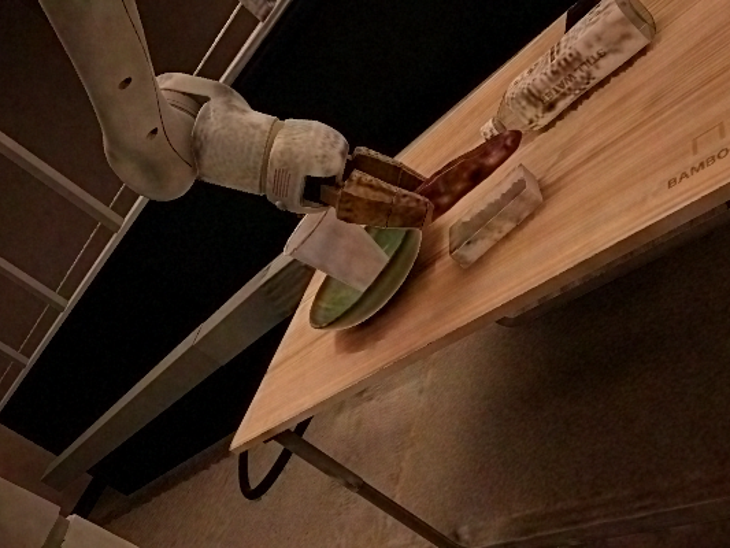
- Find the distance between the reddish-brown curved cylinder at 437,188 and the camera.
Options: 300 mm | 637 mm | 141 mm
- 637 mm
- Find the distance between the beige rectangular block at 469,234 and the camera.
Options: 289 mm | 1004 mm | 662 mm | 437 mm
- 662 mm
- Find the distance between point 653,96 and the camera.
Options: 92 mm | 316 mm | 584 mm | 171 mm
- 584 mm
